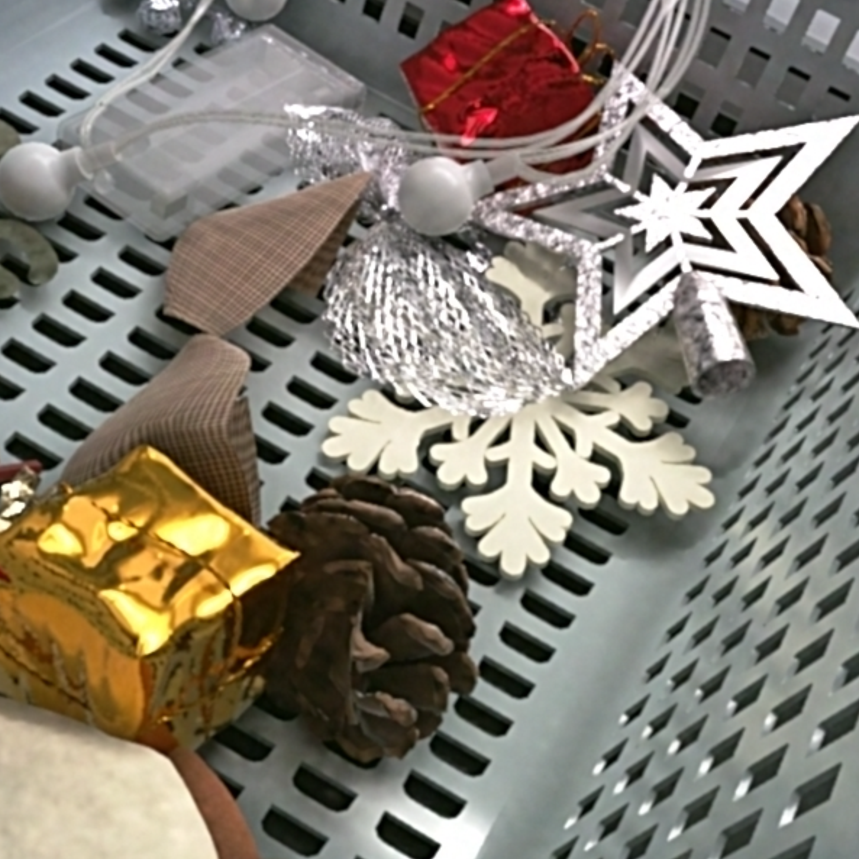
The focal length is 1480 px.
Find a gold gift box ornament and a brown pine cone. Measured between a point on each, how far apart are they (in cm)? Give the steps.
Gold gift box ornament: pixel (125, 627), depth: about 20.7 cm
Brown pine cone: pixel (399, 648), depth: about 22.7 cm
Offset in the image plane: about 3.8 cm
Depth offset = 22.7 - 20.7 = 2.0 cm
Straight-line distance = sqrt(offset in the image plane^2 + depth offset^2) = sqrt(3.8^2 + 2.0^2) = 4.3 cm
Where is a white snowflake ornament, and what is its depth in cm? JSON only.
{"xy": [371, 426], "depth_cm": 29.4}
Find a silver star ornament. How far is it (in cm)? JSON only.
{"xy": [727, 358], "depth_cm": 29.0}
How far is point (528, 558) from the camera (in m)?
0.281
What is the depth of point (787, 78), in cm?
44.6
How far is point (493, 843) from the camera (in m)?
0.244
